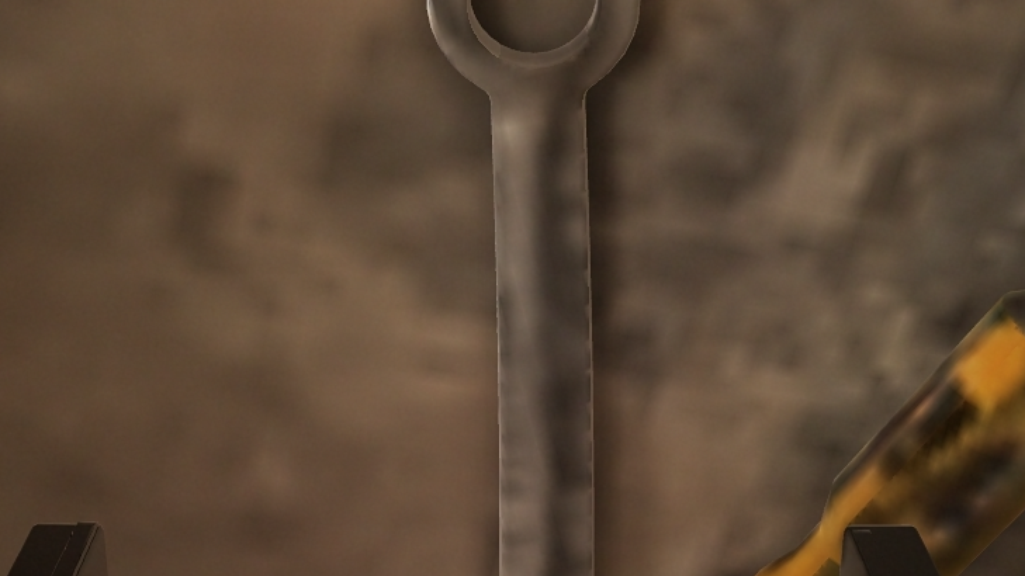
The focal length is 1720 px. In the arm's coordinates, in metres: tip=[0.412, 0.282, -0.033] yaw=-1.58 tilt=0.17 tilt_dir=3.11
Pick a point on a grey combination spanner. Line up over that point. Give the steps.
Grey combination spanner: pixel (540, 106)
Going straight down, the gripper lands at: (470, 320)
Offset right in the image ≈ 0.009 m
Offset up in the image ≈ 0.033 m
Image right, in the arm's axes = (cos(yaw), sin(yaw)) = (cos(-1.58), sin(-1.58)) = (-0.009, -1.000)
Image up, in the arm's axes = (-sin(yaw), cos(yaw)) = (1.000, -0.009)
Move = offset right × image right + offset up × image up = 0.009 × (-0.009, -1.000) + 0.033 × (1.000, -0.009) = (0.033, -0.009) m
New position = tip + move = (0.412, 0.282) + (0.033, -0.009) = (0.445, 0.273) m
Length of the move = √(0.033² + (-0.009)²) = 0.034 m
Lined up already (within 0.02 m)? 0.034 ≥ 0.02, so no
